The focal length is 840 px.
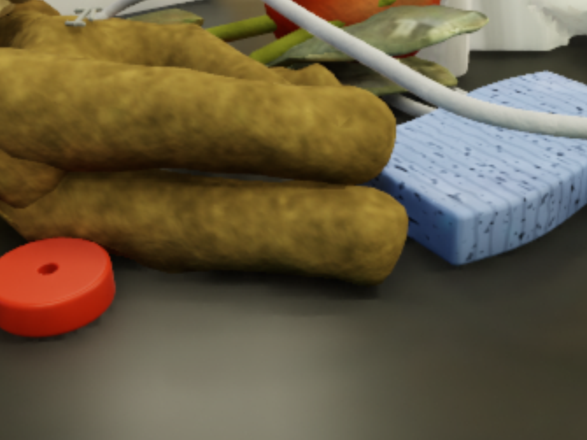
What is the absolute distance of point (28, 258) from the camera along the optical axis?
235 millimetres

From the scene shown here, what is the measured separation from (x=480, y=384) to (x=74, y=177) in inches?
4.95

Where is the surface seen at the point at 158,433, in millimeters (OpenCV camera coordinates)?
(-31, 48, 192)

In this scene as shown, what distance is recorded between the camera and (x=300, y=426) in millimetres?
193

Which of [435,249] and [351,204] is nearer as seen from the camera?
[351,204]

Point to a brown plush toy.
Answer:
[114, 85]

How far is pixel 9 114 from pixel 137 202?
1.65 inches

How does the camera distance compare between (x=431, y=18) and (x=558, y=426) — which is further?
(x=431, y=18)

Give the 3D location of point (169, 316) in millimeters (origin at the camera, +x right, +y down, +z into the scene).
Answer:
(-34, 26, 229)

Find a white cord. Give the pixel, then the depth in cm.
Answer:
(410,79), 23.5 cm

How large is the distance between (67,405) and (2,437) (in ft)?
0.052

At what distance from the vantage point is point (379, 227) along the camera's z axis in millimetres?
221

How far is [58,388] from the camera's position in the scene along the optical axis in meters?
0.206

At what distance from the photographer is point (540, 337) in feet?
0.711

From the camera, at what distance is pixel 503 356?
211 mm

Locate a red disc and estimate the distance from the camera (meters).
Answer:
[18, 288], 0.223 meters

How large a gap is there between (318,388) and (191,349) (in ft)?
0.117

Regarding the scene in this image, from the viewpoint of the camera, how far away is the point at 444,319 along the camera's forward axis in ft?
0.736

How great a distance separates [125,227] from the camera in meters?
0.237

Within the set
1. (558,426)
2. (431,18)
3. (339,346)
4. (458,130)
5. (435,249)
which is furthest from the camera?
(431,18)
